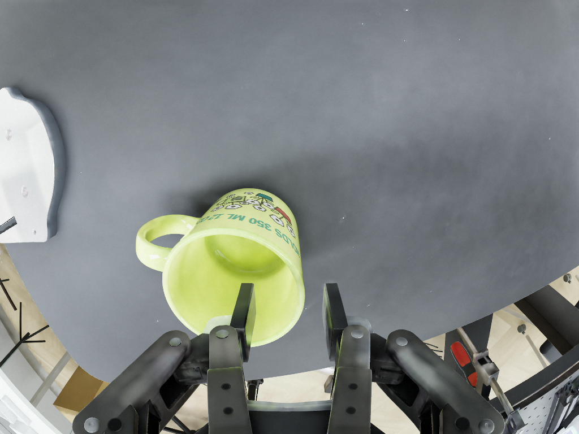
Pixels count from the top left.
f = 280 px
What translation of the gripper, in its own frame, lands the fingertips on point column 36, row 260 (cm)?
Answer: 33.8 left, 5.2 down, 10.3 forward
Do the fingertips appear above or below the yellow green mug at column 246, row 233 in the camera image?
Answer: below
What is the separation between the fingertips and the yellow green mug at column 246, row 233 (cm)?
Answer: 4.2
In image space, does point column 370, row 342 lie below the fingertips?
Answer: yes
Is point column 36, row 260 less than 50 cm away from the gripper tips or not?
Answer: yes
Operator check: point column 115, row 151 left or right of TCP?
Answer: left
